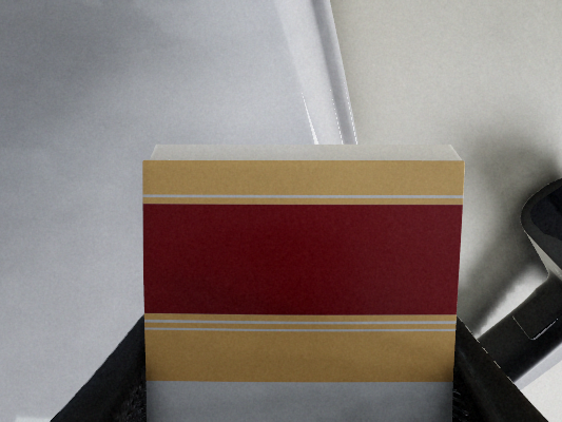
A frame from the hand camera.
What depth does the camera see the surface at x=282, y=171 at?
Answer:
7.8 cm
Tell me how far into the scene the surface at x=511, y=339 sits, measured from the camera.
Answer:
22.7 cm
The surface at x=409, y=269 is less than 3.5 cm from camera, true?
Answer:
no
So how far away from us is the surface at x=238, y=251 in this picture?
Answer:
7.9 cm
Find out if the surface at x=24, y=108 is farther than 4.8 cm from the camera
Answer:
yes
